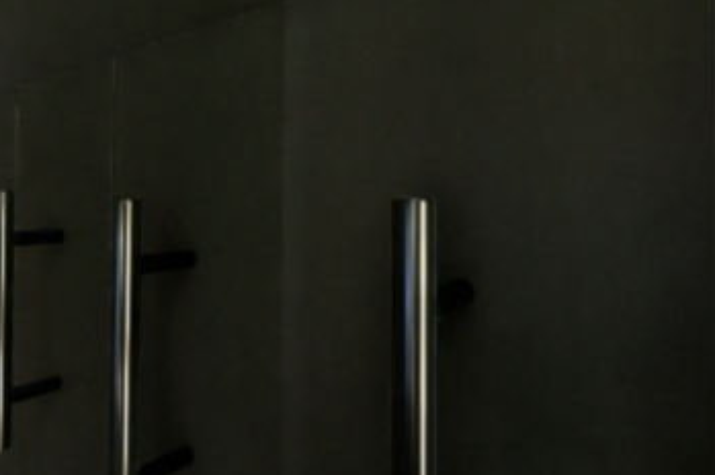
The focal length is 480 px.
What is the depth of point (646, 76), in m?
0.118
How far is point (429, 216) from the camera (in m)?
0.116
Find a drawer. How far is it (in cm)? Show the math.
Pixel: (226, 449)
Endpoints: (108, 342), (282, 342)
Size in the image = 282 − 108 = 174 px
Real size ≈ 7.3 cm
Depth = focal length × real size ÷ size in the image = 480 × 7.3 ÷ 174 = 20.1 cm
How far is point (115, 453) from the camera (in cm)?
19.5
